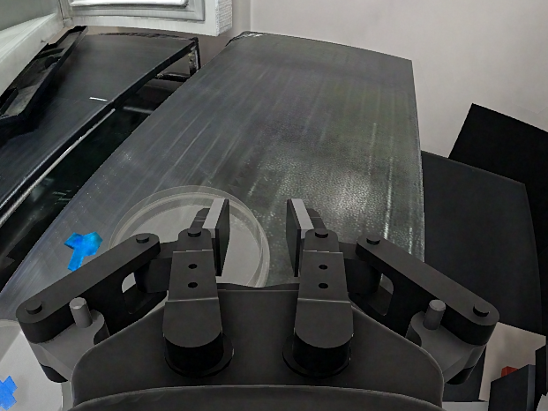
Query: Any idea how far point (346, 248) is from point (127, 315)?
(1) 116 millimeters (2) 81 millimeters (3) 167 millimeters
Result: (2) 81 millimeters
Query: Point (303, 320) or point (346, 248): which one is nearer the camera?
(1) point (303, 320) (2) point (346, 248)
Result: (1) point (303, 320)
Query: What's the 3D distance point (332, 364) to point (517, 392)?
(1) 303 millimeters (2) 144 millimeters
Result: (1) 303 millimeters
Query: How much is the distance from point (88, 264) to point (303, 320)?
(1) 70 millimeters (2) 44 millimeters
Result: (1) 70 millimeters
